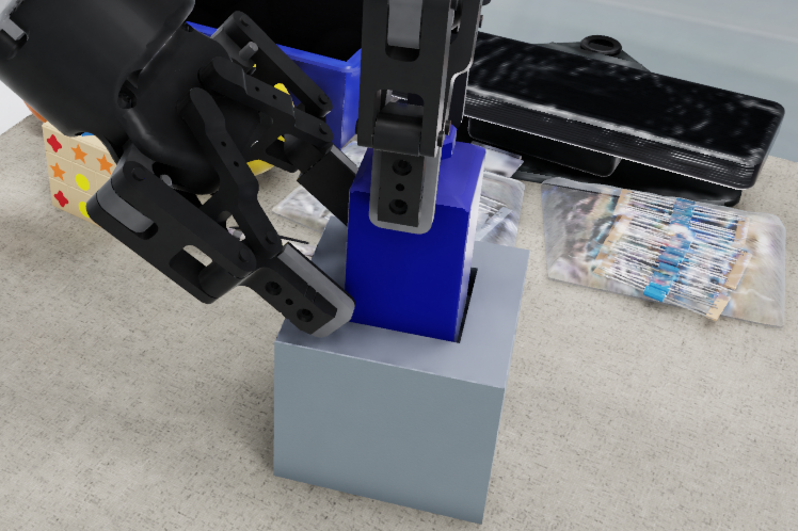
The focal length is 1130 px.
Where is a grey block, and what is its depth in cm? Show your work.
Pixel: (364, 393)
Edges: (274, 346), (506, 387)
Size in pixels = sqrt((506 - 274)^2 + (387 - 346)^2) = 236 px
Actual size: about 8.9 cm
Distance = focal length * actual size / size in pixels = 1130 * 8.9 / 236 = 42.6 cm
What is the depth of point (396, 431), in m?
0.443
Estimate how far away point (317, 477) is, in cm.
47.2
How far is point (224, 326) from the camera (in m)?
0.558
